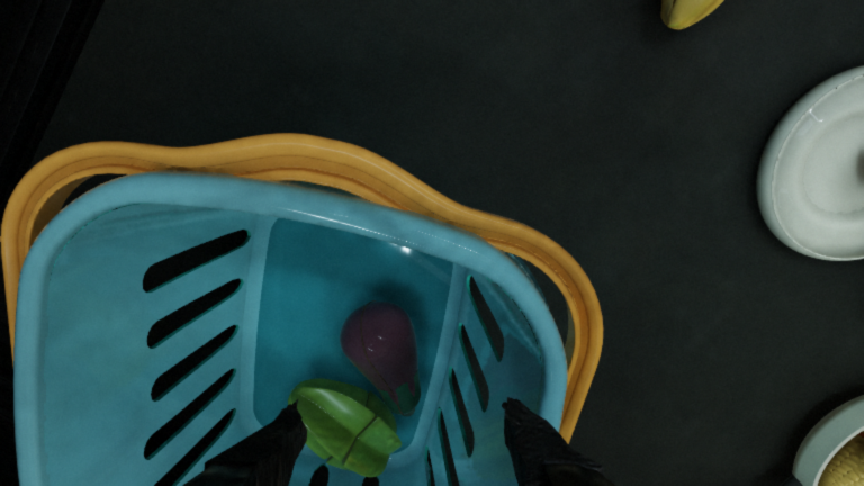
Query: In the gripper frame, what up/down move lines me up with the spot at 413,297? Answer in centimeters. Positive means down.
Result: 6.1
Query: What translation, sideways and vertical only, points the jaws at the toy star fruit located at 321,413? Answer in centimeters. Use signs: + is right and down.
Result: -5.7, 11.2
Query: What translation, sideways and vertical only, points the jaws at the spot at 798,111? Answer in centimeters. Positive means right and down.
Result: 19.6, -4.9
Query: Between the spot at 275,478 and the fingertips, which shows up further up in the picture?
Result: the fingertips
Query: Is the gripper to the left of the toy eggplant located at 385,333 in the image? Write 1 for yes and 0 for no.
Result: 0
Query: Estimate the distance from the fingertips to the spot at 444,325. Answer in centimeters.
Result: 15.5
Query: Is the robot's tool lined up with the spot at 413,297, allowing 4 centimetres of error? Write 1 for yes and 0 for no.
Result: 0
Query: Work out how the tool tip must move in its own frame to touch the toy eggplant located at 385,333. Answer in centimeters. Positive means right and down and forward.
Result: -1.7, 5.7, 9.7
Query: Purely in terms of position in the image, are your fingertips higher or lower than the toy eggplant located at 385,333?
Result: lower
